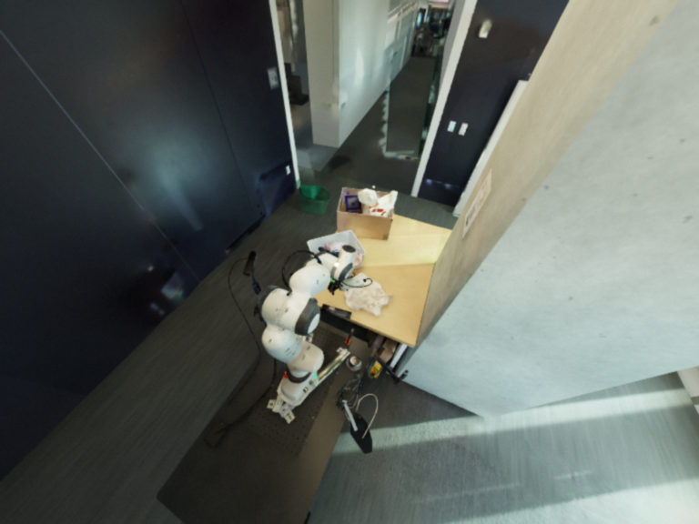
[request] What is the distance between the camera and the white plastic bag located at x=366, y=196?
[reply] Approximately 1.80 meters.
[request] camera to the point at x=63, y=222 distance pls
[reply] Maybe 1.38 meters.
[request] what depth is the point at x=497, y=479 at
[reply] The depth is 1.57 meters.
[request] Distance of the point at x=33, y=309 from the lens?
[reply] Around 1.37 meters.
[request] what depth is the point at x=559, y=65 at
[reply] About 0.68 meters from the camera.
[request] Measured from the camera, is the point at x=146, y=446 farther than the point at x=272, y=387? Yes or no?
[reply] yes
